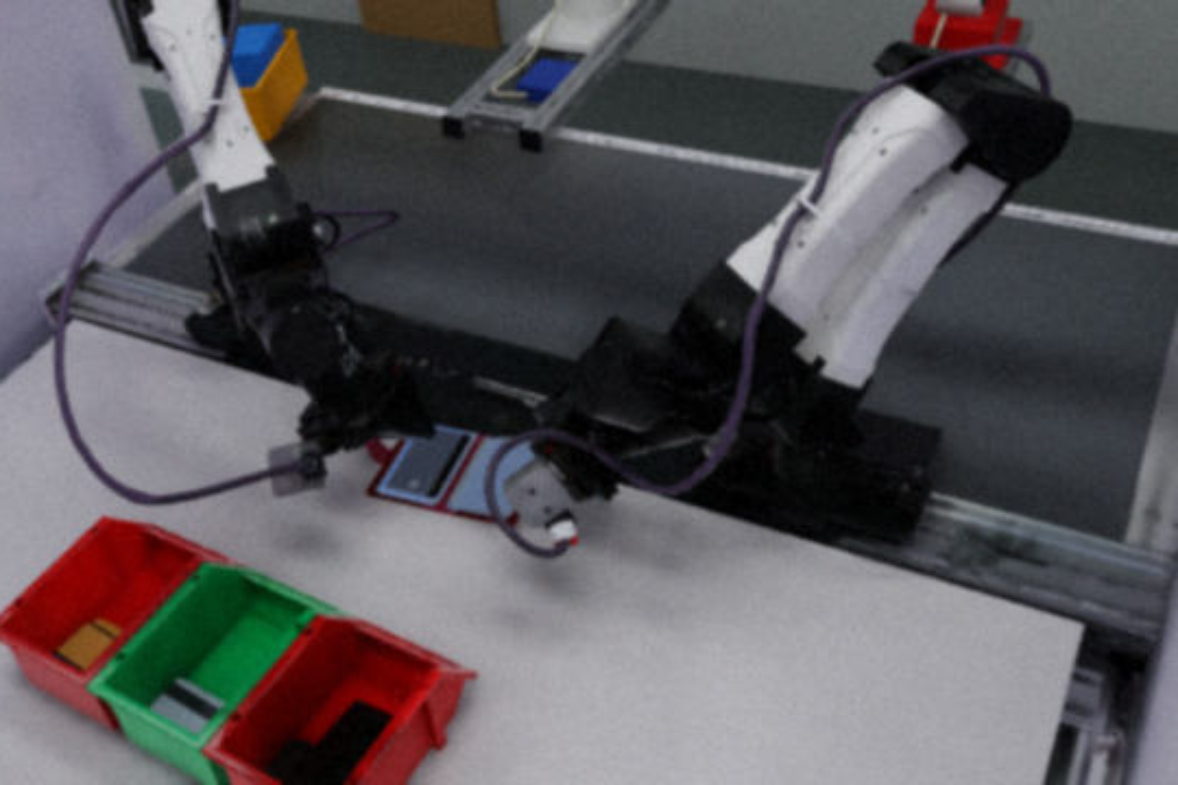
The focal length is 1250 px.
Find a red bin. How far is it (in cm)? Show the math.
Location: (62, 602)
Opposite edges: (41, 690), (167, 531)
Size in the image = sqrt((167 - 41)^2 + (690 - 531)^2) = 203 px
True size: about 16.9 cm
Distance = focal length * true size / size in the image = 1250 * 16.9 / 203 = 104.1 cm
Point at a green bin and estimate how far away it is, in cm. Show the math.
Location: (214, 620)
Opposite edges: (147, 749), (272, 580)
Size in the image = sqrt((272 - 147)^2 + (749 - 580)^2) = 210 px
True size: about 16.9 cm
Distance = focal length * true size / size in the image = 1250 * 16.9 / 210 = 100.6 cm
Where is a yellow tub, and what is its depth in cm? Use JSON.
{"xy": [258, 103], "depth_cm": 169.4}
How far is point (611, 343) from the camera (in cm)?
92.8
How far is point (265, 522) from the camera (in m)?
1.190
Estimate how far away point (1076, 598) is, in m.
1.017
